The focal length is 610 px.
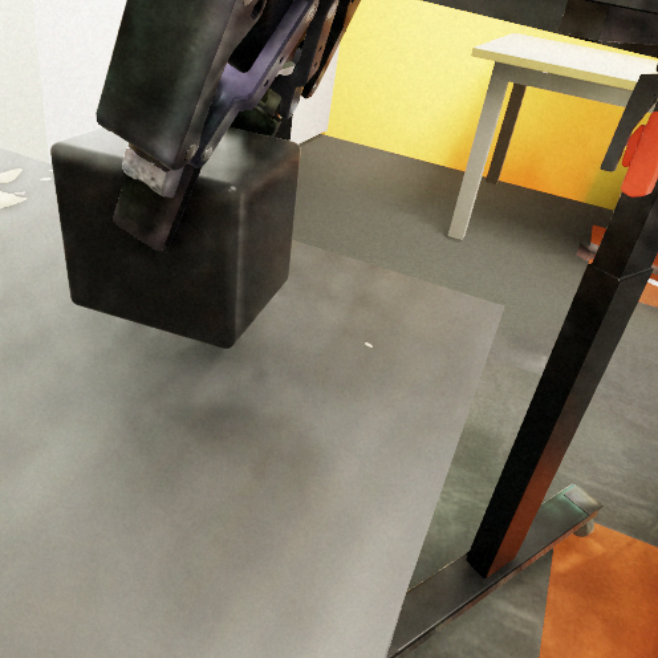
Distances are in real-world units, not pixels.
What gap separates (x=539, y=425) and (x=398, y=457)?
24.52 inches

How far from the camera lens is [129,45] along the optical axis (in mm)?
164

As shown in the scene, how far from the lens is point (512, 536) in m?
0.948

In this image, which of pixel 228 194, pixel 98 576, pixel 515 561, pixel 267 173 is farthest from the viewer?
pixel 515 561

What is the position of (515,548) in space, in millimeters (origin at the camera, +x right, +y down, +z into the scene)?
(303, 357, 993)

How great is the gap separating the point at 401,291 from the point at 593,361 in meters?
0.482

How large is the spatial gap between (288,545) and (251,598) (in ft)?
0.078

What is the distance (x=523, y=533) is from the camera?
0.977 metres

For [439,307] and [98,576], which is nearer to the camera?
[98,576]

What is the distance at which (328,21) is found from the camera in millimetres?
227

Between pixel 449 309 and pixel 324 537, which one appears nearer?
pixel 324 537

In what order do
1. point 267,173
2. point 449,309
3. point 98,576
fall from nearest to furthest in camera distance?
point 98,576 → point 267,173 → point 449,309

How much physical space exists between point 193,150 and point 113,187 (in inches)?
2.34

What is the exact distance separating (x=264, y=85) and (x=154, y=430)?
0.139 meters

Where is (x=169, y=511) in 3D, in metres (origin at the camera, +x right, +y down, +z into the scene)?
(-0.056, 0.064, 0.216)

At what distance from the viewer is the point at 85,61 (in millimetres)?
1692

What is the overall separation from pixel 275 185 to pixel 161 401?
0.104 metres

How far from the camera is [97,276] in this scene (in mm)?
252

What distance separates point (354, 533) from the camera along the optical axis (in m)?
0.220

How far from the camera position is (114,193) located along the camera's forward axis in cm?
22.8

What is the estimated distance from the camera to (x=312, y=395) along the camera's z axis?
28.3cm

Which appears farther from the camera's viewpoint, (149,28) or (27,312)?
(27,312)

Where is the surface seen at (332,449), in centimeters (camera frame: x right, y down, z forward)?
(0.1, 5.0, 25.5)
